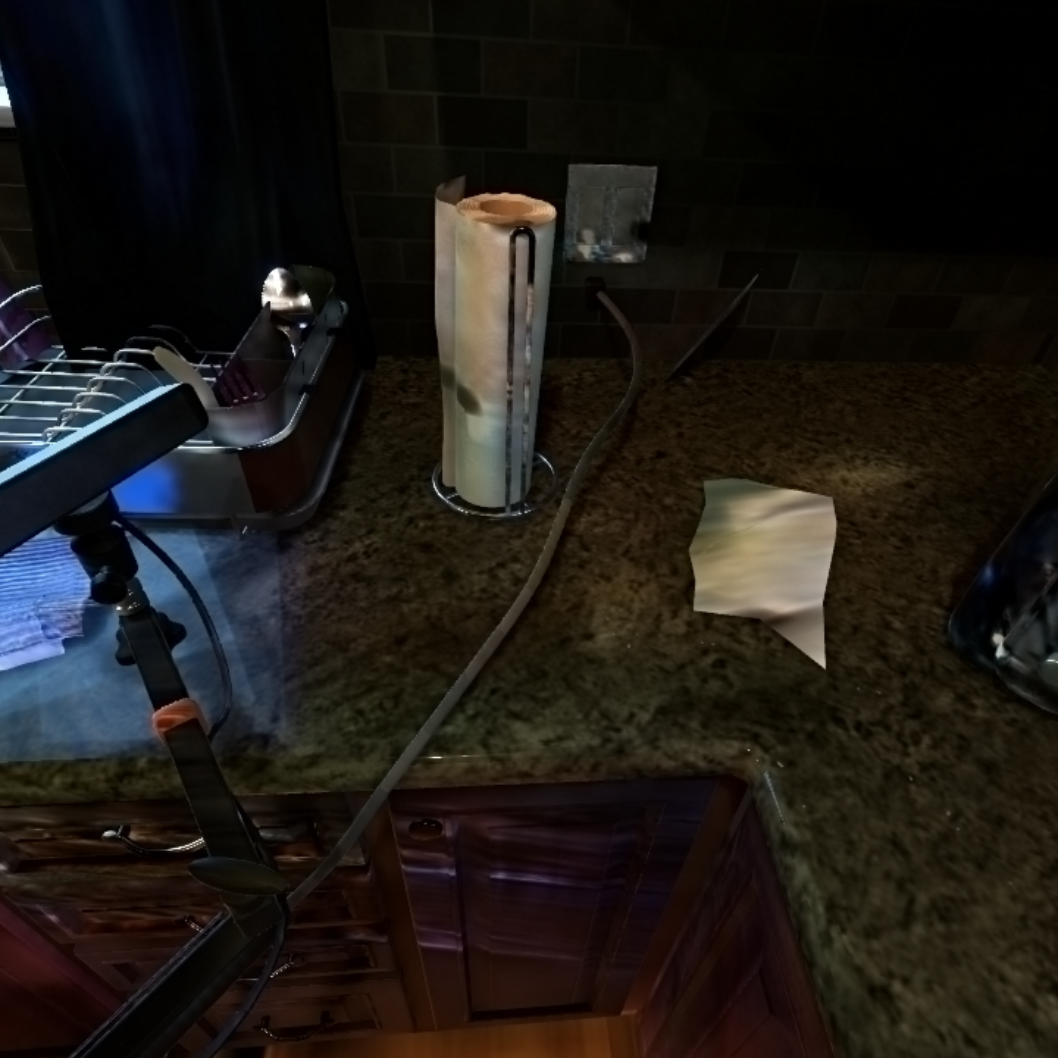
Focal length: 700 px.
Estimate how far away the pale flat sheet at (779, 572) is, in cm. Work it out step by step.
Actual size: about 12.5 cm
Endpoints: (692, 566), (827, 576)
Size in pixels = sqrt((827 - 692)^2 + (576 - 566)^2) = 135 px
Distance from the camera = focal length * actual size / size in pixels = 700 * 12.5 / 135 = 64.8 cm
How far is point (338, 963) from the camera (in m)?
0.819
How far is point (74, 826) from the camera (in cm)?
54.8
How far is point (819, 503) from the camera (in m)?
0.735
